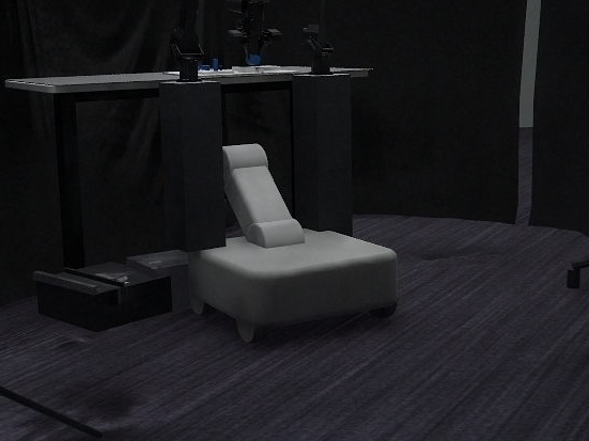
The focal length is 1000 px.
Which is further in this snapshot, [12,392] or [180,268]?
[180,268]

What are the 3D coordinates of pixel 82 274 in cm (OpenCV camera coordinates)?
(-68.6, 17.7, 322.7)

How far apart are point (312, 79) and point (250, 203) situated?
0.458m

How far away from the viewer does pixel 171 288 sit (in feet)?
10.619

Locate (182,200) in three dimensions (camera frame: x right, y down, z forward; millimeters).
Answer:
(-344, -62, 3051)

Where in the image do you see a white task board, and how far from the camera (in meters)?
(264, 71), 3.567 meters

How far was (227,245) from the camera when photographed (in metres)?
3.171

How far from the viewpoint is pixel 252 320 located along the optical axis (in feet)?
9.308

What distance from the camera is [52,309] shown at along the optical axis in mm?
3187

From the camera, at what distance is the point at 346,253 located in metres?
3.014

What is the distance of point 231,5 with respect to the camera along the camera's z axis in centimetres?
342.4

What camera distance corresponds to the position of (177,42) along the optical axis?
302.2 cm

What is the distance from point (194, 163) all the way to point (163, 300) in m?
0.481

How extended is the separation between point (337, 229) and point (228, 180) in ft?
1.339

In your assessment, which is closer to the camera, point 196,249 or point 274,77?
point 196,249

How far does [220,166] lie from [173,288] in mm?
450

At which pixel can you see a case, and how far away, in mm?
[113, 306], 3072 mm

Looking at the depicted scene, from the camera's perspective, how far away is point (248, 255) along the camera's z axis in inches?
118.63

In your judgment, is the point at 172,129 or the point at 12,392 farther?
the point at 172,129
